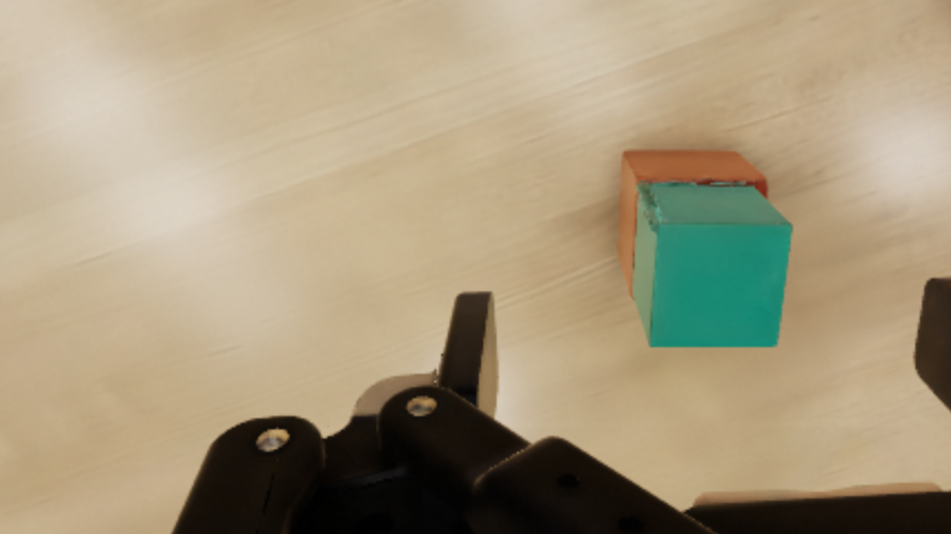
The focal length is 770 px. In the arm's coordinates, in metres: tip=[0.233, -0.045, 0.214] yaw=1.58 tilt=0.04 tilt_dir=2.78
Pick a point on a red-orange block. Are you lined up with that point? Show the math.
Red-orange block: pixel (667, 170)
Where the gripper would land: (609, 133)
Gap right in the picture ~ 0.018 m
Gap up in the picture ~ -0.007 m
Picture right, in the arm's axes = (cos(yaw), sin(yaw)) = (cos(1.58), sin(1.58)) = (-0.009, 1.000)
Picture up, in the arm's axes = (-sin(yaw), cos(yaw)) = (-1.000, -0.009)
Move = gap right * picture right + gap up * picture up = 0.018 * (-0.009, 1.000) + (-0.007) * (-1.000, -0.009) = (0.007, 0.018) m
New position = tip + move = (0.233, -0.045) + (0.007, 0.018) = (0.240, -0.027) m
Length of the move = sqrt(0.007**2 + 0.018**2) = 0.019 m
Lined up (within 0.02 m)? 0.019 < 0.02, so yes
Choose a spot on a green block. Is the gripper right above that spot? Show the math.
Green block: pixel (700, 281)
Where the gripper would land: (609, 133)
Gap right in the picture ~ 0.020 m
Gap up in the picture ~ -0.030 m
Picture right, in the arm's axes = (cos(yaw), sin(yaw)) = (cos(1.58), sin(1.58)) = (-0.009, 1.000)
Picture up, in the arm's axes = (-sin(yaw), cos(yaw)) = (-1.000, -0.009)
Move = gap right * picture right + gap up * picture up = 0.020 * (-0.009, 1.000) + (-0.030) * (-1.000, -0.009) = (0.030, 0.020) m
New position = tip + move = (0.233, -0.045) + (0.030, 0.020) = (0.263, -0.025) m
Length of the move = sqrt(0.030**2 + 0.020**2) = 0.036 m
Lined up (within 0.02 m)? 0.036 >= 0.02, so no
